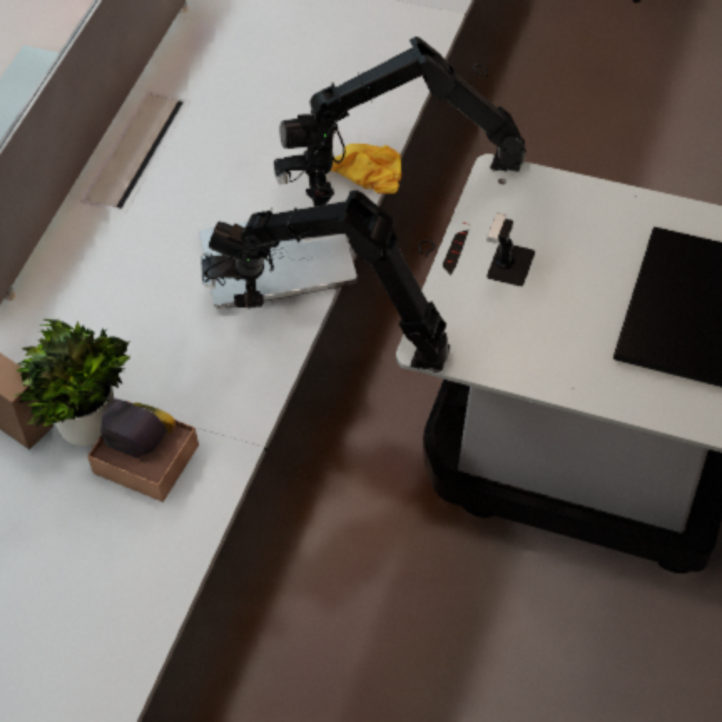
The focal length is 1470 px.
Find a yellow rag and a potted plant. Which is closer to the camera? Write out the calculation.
Yellow rag: pixel (375, 161), depth ≈ 343.4 cm
Potted plant: pixel (64, 378), depth ≈ 285.8 cm
Compare the depths: 285.8 < 343.4
Closer: potted plant
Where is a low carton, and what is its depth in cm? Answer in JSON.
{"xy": [134, 482], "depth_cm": 294.7}
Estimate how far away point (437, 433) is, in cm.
372.8
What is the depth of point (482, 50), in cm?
478.1
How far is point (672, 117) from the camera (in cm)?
456.2
